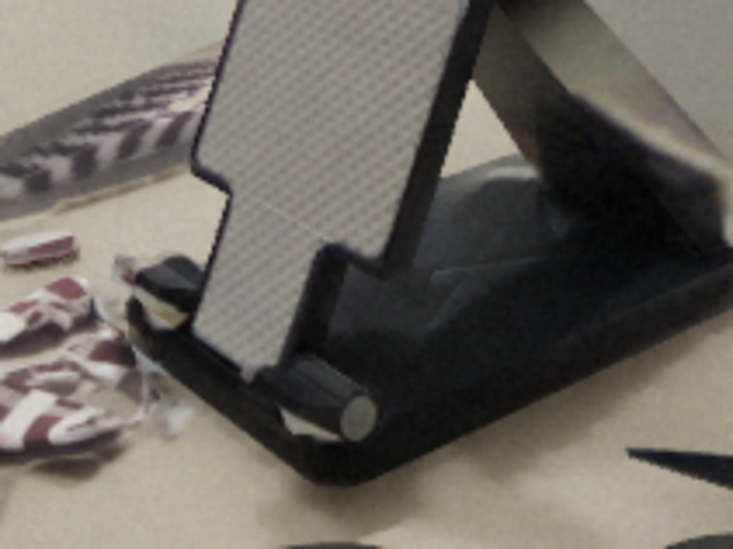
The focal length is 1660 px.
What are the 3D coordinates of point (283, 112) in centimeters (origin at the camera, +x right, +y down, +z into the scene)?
(-1.5, -3.0, 31.0)

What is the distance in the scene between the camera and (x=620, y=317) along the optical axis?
1.072 ft

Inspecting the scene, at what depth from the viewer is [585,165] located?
35.1 centimetres

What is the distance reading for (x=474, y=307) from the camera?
1.093 ft

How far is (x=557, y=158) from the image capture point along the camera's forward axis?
14.22 inches

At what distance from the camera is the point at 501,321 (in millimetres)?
327

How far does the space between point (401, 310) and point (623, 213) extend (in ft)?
0.199

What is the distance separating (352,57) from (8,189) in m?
0.146

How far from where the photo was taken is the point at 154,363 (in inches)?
13.48

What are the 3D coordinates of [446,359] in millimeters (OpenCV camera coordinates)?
(15, 16, 316)

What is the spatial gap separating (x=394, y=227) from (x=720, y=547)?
0.119 metres

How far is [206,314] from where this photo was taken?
12.65 inches

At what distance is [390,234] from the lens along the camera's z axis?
0.935 feet

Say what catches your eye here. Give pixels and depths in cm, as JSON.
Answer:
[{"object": "striped fabric", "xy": [67, 147], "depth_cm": 43.9}, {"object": "black folding stand", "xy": [314, 123], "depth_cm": 30.3}]

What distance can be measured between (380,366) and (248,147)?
0.048 meters
